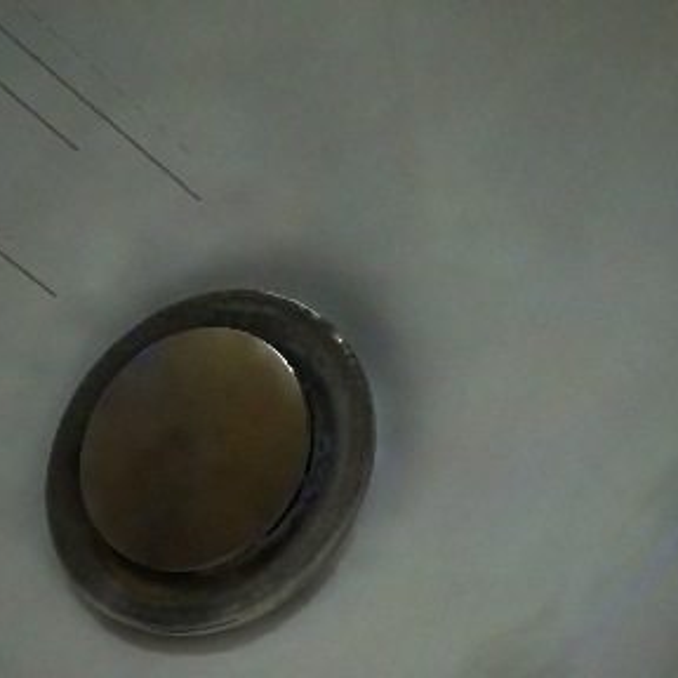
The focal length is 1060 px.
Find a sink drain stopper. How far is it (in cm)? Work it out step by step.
Position in the image: (147, 483)
Edge pixels: (195, 329), (195, 569)
Apparent size = 569 - 329 = 240 px
Actual size ≈ 3.8 cm
Distance = focal length · actual size / apparent size = 1060 · 3.8 / 240 = 16.8 cm
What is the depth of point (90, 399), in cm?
17.8
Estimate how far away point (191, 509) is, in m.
0.156
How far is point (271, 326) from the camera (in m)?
0.173
